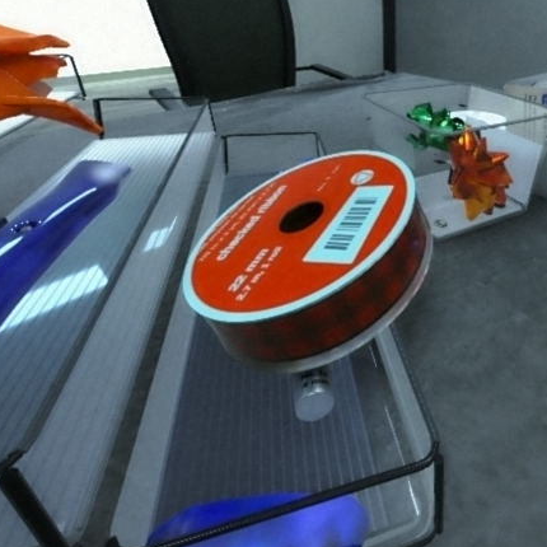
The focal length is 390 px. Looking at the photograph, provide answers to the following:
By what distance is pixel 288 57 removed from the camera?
3.965 ft

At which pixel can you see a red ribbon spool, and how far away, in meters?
[326,230], 0.152 meters

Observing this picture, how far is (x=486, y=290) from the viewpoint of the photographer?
19.3cm

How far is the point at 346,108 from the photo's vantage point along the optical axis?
0.47 m

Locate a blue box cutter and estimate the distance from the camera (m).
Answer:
(10,266), 0.165 m

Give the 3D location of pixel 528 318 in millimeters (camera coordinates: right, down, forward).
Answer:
(121, 21, 175)

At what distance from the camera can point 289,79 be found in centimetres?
125.2

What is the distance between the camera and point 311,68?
124.4 cm

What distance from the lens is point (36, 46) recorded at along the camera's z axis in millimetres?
217

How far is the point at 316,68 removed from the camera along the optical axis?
1225 millimetres

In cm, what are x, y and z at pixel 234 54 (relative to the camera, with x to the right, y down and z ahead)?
(-12.3, -69.1, 114.6)

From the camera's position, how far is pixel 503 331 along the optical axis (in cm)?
17.3
